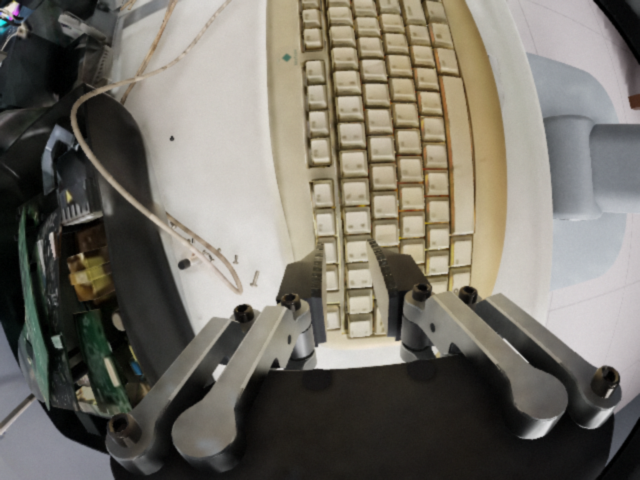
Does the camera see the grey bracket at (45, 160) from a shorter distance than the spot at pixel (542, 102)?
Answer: yes
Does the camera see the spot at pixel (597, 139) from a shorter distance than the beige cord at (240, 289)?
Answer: no
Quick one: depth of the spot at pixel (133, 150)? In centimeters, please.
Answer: roughly 16.9 centimeters
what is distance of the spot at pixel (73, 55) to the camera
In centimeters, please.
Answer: roughly 16.7 centimeters
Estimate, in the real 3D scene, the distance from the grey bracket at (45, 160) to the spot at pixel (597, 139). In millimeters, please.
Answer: roughly 736 millimeters
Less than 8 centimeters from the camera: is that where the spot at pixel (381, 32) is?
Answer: no
